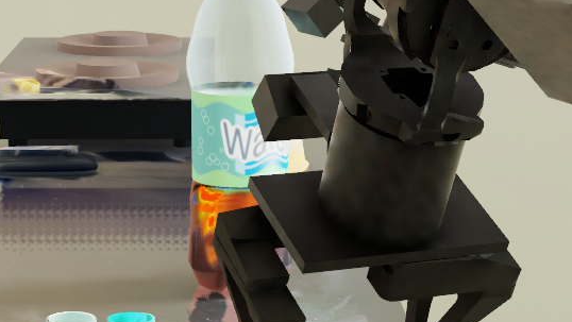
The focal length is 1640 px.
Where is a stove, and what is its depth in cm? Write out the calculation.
Position in the image: (69, 71)
Endpoints: (36, 73), (177, 73)
Size in the image = 177 - 36 = 141 px
Physical size ≈ 16.6 cm
Distance from the camera = focal length · physical size / size in the image = 1640 · 16.6 / 141 = 193.1 cm
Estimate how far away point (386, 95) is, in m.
0.688
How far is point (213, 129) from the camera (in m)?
1.313
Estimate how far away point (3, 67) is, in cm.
206.5
